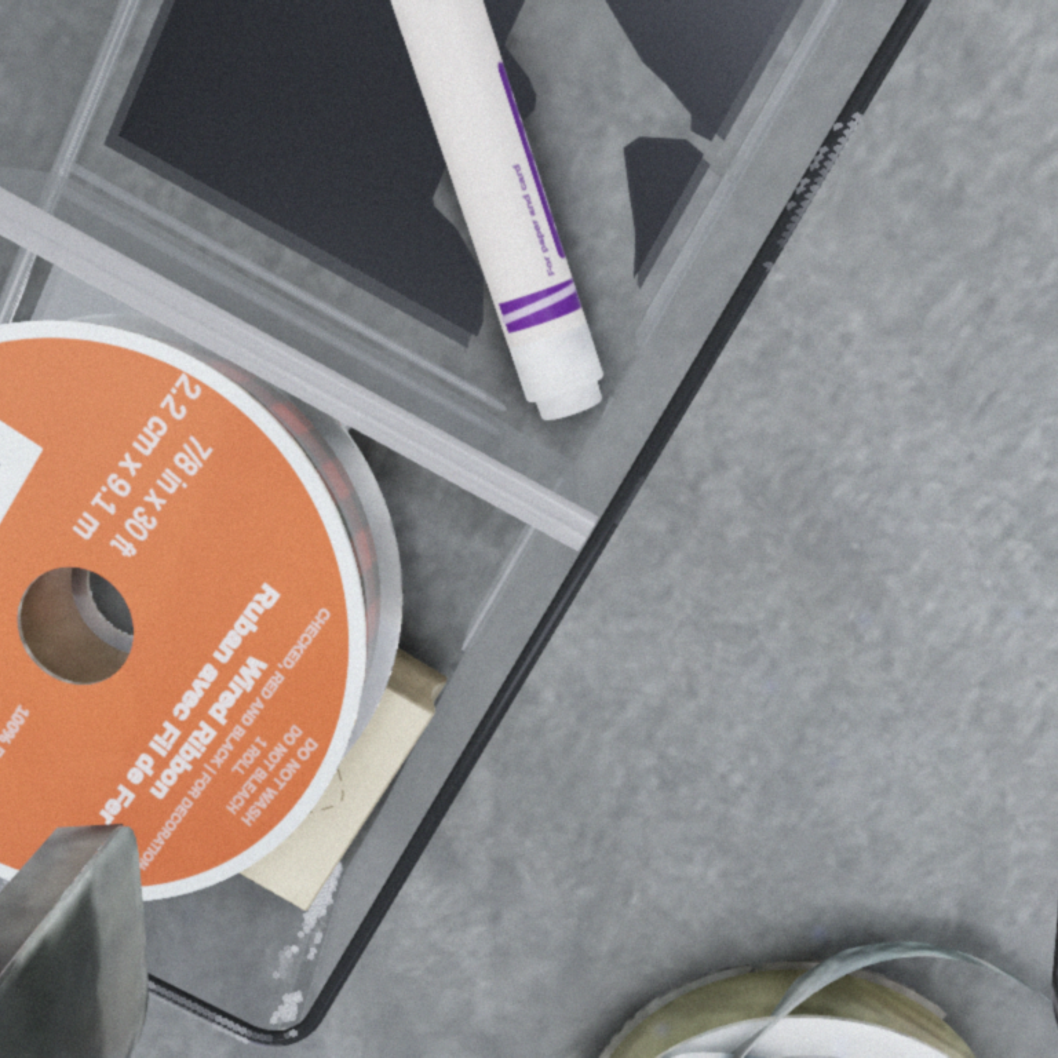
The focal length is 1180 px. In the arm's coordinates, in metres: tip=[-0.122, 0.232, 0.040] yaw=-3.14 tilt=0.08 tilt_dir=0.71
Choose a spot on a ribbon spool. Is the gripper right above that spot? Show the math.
Ribbon spool: pixel (831, 965)
Going straight down, the gripper lands at: (605, 533)
Gap right in the image ~ 0.050 m
Gap up in the image ~ -0.095 m
Image right, in the arm's axes = (cos(yaw), sin(yaw)) = (cos(-3.14), sin(-3.14)) = (-1.000, -0.002)
Image up, in the arm's axes = (-sin(yaw), cos(yaw)) = (0.002, -1.000)
Move = gap right * image right + gap up * image up = 0.050 * (-1.000, -0.002) + (-0.095) * (0.002, -1.000) = (-0.050, 0.095) m
Goal = tip + move = (-0.122, 0.232) + (-0.050, 0.095) = (-0.172, 0.327) m
Length of the move = sqrt((-0.050)**2 + 0.095**2) = 0.107 m
Lined up (within 0.02 m)? 0.107 >= 0.02, so no
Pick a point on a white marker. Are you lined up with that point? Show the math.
White marker: pixel (514, 259)
Going straight down, the gripper lands at: (605, 533)
Gap right in the image ~ -0.017 m
Gap up in the image ~ 0.055 m
Image right, in the arm's axes = (cos(yaw), sin(yaw)) = (cos(-3.14), sin(-3.14)) = (-1.000, -0.002)
Image up, in the arm's axes = (-sin(yaw), cos(yaw)) = (0.002, -1.000)
Move = gap right * image right + gap up * image up = -0.017 * (-1.000, -0.002) + 0.055 * (0.002, -1.000) = (0.017, -0.055) m
Goal = tip + move = (-0.122, 0.232) + (0.017, -0.055) = (-0.105, 0.177) m
Length of the move = sqrt(0.017**2 + (-0.055)**2) = 0.058 m
Lined up (within 0.02 m)? 0.058 >= 0.02, so no
